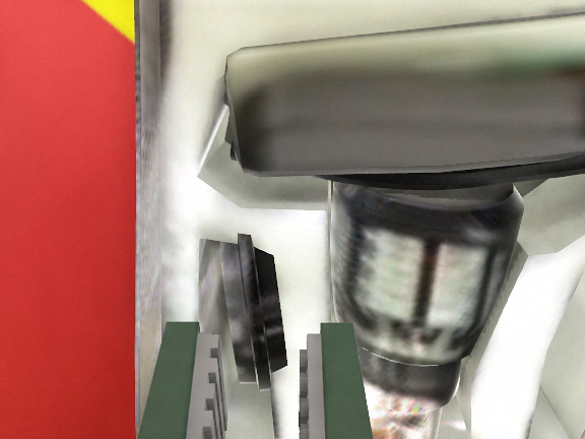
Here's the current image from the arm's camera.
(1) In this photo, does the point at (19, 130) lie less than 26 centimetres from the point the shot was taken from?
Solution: Yes
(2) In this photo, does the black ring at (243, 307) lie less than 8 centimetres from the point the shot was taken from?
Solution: No
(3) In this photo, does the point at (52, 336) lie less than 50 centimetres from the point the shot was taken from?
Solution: Yes
